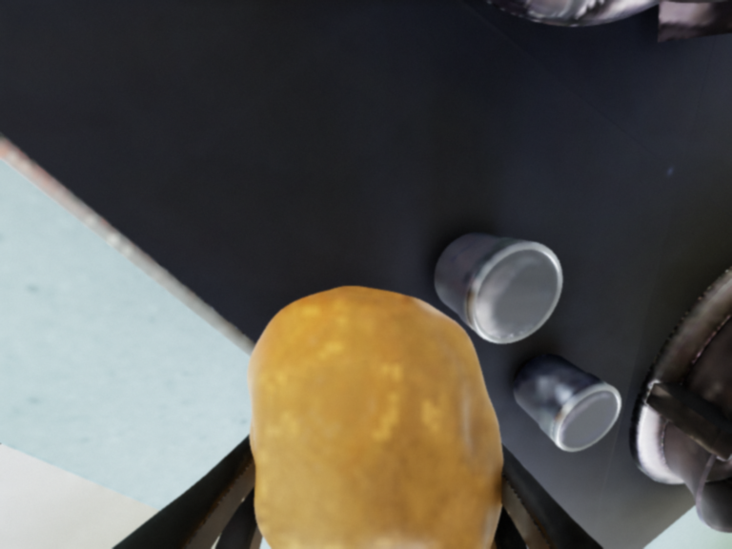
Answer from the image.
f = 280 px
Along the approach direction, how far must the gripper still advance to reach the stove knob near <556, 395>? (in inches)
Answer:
Looks like 1.8 in.
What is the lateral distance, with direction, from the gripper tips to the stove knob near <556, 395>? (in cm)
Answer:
Should be 8.5 cm right.
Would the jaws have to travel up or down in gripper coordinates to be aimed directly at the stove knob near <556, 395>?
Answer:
You'd move down.
